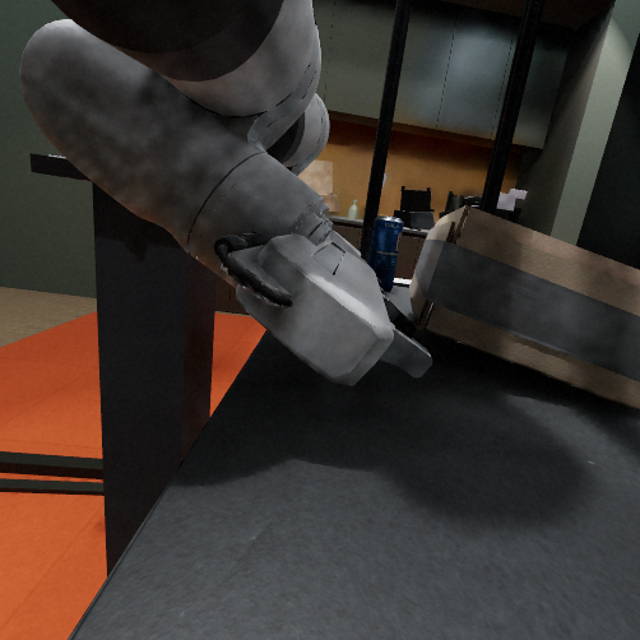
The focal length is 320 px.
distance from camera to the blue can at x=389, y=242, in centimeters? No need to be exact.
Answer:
It's about 54 cm away.
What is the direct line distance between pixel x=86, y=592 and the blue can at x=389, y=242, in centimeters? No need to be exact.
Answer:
Around 94 cm, point to point.
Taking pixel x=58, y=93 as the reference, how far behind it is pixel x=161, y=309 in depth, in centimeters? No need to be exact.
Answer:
By about 38 cm.
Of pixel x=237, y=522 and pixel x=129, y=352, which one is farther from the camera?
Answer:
Pixel x=129, y=352 is farther.
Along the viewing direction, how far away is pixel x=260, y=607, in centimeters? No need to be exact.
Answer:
Maybe 11 cm.
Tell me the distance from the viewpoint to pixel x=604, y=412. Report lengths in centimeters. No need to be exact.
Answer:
That's 24 cm.
